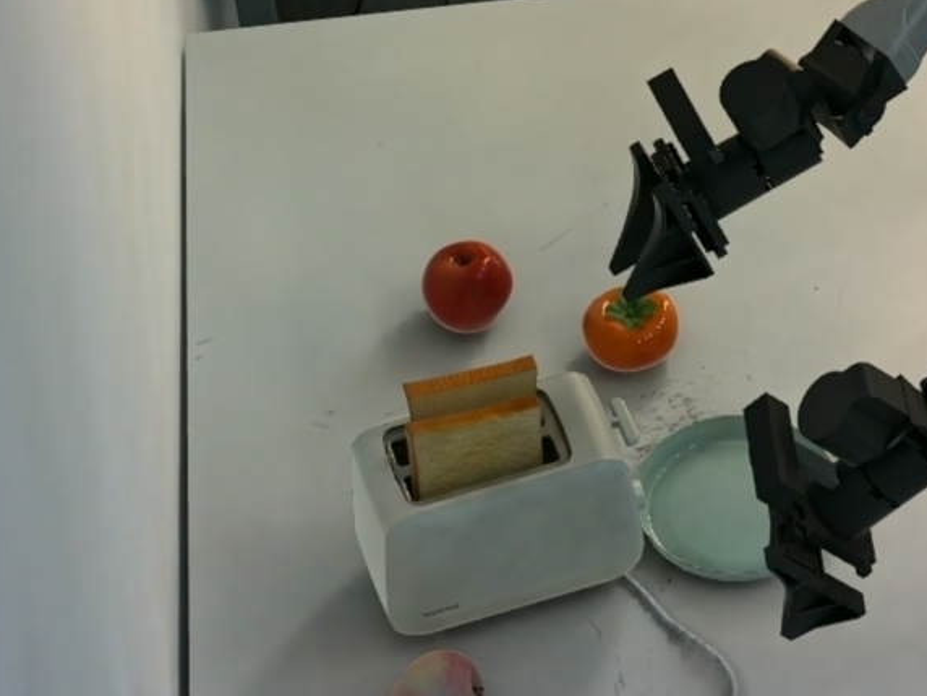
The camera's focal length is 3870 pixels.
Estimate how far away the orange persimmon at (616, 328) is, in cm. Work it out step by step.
Actual size ≈ 8.7 cm
Edge pixels: (581, 328), (678, 328)
Size in the image = 678 - 581 = 97 px
Depth = focal length * actual size / size in the image = 3870 * 8.7 / 97 = 347.1 cm
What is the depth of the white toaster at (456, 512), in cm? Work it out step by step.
Actual size ≈ 24.6 cm
Edge pixels: (358, 541), (626, 464)
Size in the image = sqrt((626 - 358)^2 + (541 - 464)^2) = 279 px
Depth = focal length * actual size / size in the image = 3870 * 24.6 / 279 = 341.2 cm
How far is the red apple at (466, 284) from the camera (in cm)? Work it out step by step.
Actual size ≈ 8.4 cm
Edge pixels: (434, 317), (499, 253)
Size in the image = sqrt((499 - 434)^2 + (317 - 253)^2) = 91 px
Depth = focal length * actual size / size in the image = 3870 * 8.4 / 91 = 357.2 cm
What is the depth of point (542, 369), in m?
3.52
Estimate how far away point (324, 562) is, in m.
3.38
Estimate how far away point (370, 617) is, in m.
3.34
